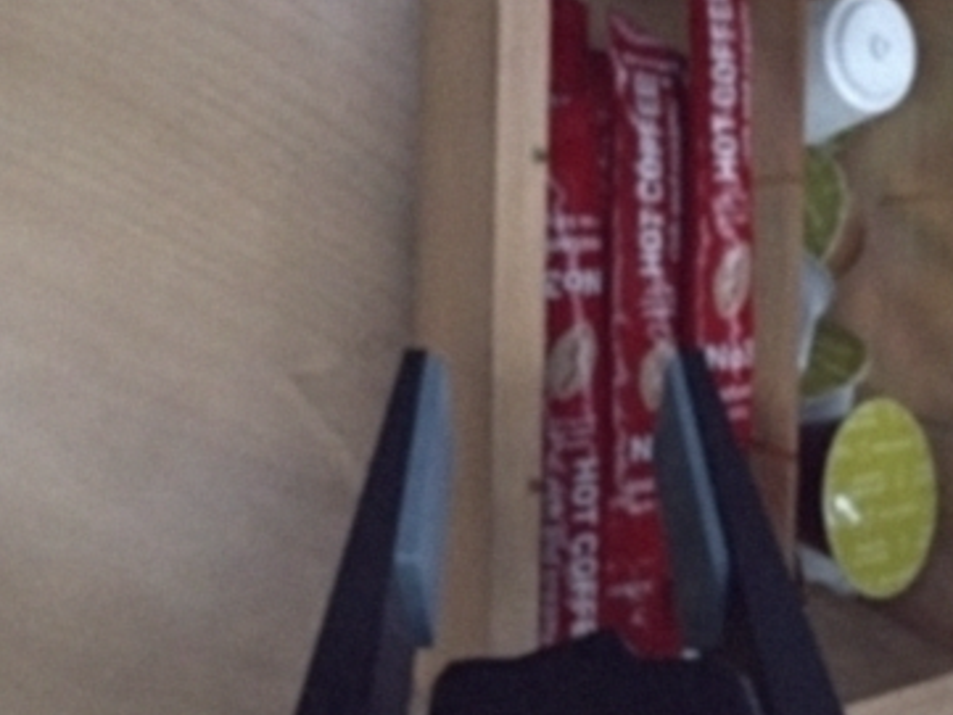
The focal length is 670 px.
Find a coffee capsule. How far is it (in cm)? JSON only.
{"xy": [875, 528], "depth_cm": 18.4}
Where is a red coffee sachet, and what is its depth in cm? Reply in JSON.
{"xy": [714, 101], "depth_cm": 16.3}
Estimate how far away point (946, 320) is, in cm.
20.4
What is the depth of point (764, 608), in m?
0.084
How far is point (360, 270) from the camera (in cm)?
20.5
